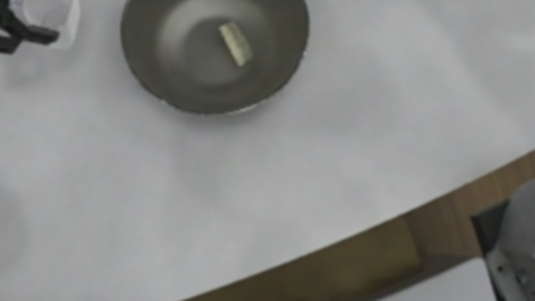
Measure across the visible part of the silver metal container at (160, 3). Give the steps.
Real size ≈ 22.0 cm
Opposite edges: (120, 29), (309, 29)
Apparent size = 309 − 120 = 189 px
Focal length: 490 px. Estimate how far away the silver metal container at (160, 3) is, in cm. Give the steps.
Distance from the camera = focal length × real size ÷ apparent size = 490 × 22.0 ÷ 189 = 57.0 cm
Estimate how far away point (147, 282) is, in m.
0.579
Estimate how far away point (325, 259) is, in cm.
106.0
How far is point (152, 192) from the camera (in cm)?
60.0
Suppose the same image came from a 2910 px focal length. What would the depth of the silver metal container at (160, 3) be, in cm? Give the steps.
Distance from the camera = focal length × real size ÷ apparent size = 2910 × 22.0 ÷ 189 = 338.7 cm
